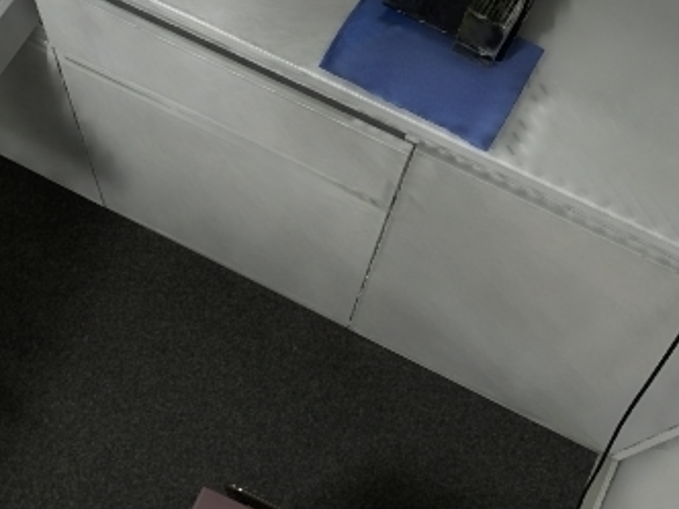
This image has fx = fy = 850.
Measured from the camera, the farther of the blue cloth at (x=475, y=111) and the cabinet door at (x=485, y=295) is the cabinet door.
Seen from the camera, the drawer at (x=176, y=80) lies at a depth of 1.28 m.
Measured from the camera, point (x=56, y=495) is 1.71 m away.
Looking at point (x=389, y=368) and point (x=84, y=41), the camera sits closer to point (x=84, y=41).
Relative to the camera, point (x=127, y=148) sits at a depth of 1.57 m.
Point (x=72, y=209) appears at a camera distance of 1.99 m.
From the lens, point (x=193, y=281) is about 1.95 m away.
